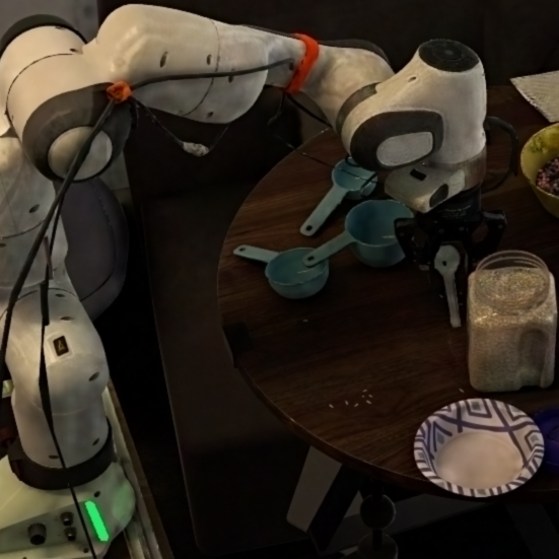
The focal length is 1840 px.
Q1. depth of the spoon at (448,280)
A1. Roughly 7.8 ft.

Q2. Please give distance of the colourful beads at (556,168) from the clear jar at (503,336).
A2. The distance is about 1.3 ft.

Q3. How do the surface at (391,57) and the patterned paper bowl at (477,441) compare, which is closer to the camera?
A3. The patterned paper bowl at (477,441) sits closer.

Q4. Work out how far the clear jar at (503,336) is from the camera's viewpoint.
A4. Roughly 7.1 ft.

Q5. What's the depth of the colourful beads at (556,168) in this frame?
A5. The depth is 8.1 ft.

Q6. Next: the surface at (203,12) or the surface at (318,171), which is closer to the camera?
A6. That would be the surface at (318,171).

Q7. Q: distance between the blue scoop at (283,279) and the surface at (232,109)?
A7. It comes to 1.5 ft.

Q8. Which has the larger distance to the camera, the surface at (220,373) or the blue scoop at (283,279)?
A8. That would be the surface at (220,373).

